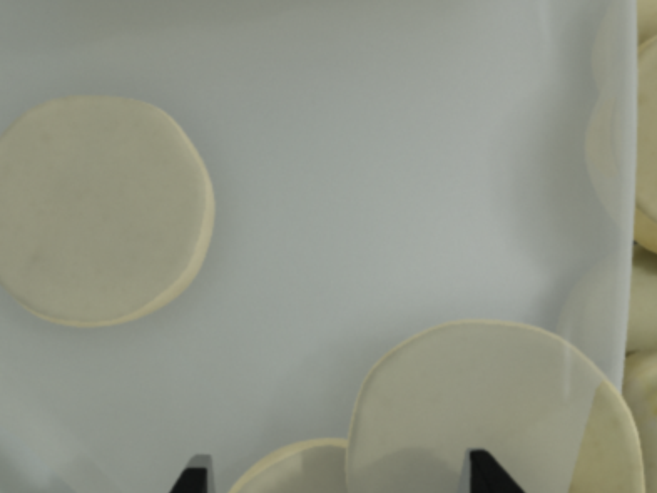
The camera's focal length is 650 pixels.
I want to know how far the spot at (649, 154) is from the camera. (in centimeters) 13.5cm
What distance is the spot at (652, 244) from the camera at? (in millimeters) 141mm
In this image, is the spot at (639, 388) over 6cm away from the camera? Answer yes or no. yes
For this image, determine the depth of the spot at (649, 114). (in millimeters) 136mm
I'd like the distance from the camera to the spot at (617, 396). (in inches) 4.6in
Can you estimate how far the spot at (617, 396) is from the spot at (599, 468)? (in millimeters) 13mm
